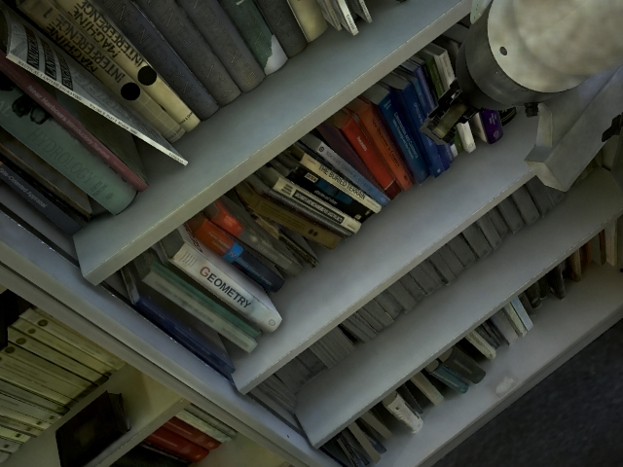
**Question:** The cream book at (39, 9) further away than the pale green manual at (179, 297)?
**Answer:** no

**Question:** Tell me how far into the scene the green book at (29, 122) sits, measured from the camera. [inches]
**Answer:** The depth is 24.3 in.

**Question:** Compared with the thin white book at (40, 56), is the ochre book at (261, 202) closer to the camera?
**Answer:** no

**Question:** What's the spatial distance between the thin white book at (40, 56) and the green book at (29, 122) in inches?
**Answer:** Estimated: 2.9 in.

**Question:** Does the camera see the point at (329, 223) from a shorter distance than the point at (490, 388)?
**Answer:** yes

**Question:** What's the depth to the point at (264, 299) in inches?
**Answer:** About 39.7 in.

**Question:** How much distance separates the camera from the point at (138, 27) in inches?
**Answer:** The point at (138, 27) sits about 26.7 in away.

